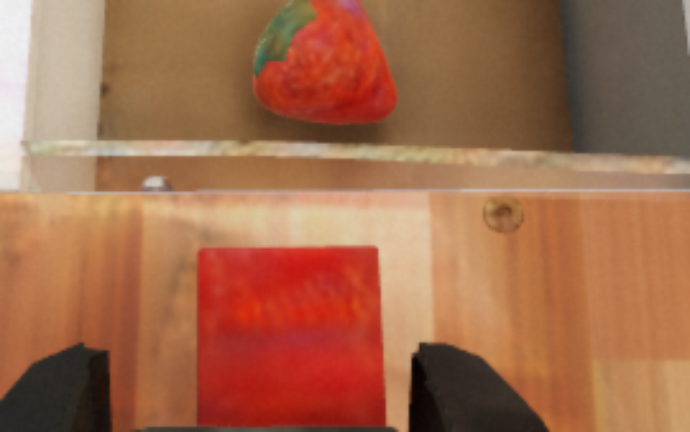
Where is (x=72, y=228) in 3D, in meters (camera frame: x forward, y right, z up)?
(0.251, -0.057, -0.003)

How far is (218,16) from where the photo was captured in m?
0.39

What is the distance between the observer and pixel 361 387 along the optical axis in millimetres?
185

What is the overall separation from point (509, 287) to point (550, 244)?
13 mm

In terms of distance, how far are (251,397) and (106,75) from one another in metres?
0.22

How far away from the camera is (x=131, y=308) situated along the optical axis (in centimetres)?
24.7

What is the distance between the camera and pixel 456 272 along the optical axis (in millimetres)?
254

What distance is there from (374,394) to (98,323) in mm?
82

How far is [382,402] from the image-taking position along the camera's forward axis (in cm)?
18.5

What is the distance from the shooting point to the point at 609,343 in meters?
0.25

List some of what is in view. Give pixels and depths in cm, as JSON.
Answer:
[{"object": "red strawberry", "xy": [353, 83], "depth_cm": 34.6}]

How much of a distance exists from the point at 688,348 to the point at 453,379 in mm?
86

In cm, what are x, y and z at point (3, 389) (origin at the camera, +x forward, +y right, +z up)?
(24.1, -6.9, -3.5)

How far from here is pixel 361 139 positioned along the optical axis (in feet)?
1.24

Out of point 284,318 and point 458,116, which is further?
point 458,116

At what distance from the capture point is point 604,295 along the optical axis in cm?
25.5

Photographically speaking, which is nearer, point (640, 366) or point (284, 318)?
point (284, 318)

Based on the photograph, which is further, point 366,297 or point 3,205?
point 3,205
